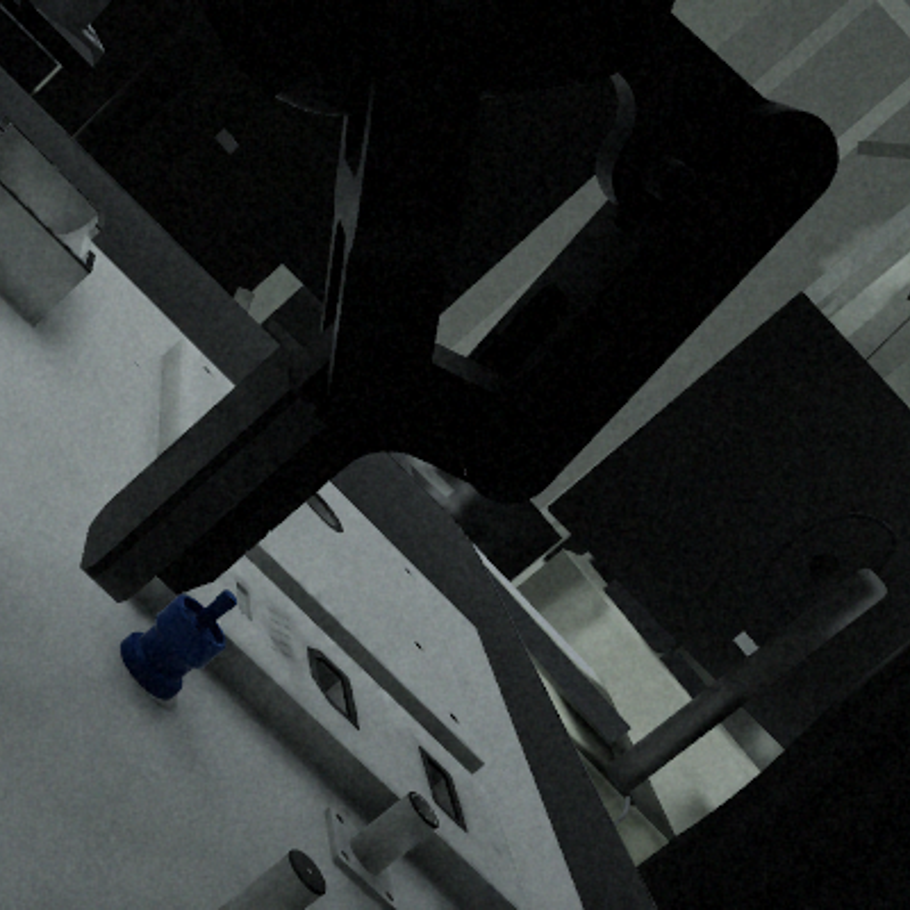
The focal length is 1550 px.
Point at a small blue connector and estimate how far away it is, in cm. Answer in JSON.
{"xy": [169, 644], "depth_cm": 27.2}
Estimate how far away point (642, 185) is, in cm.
19.0
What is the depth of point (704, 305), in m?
0.187
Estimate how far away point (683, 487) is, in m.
1.682
